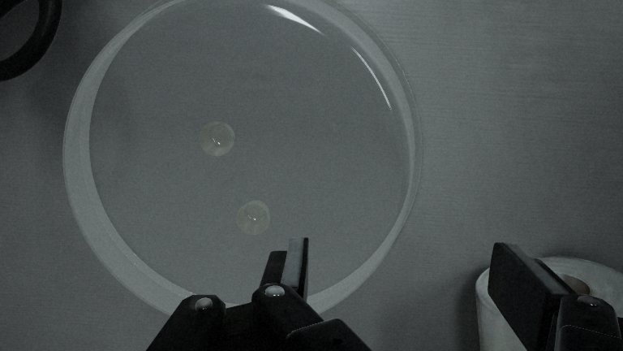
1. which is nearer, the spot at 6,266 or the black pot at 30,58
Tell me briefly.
The black pot at 30,58, I think.
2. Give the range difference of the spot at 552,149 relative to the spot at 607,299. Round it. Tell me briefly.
Around 2 inches deeper.
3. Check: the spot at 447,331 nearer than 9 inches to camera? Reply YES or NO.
NO.
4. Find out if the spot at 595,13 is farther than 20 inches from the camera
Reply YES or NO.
NO.
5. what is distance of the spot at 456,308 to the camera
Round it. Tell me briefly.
14 inches from the camera.
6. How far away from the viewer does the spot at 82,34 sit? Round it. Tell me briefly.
Roughly 13 inches.
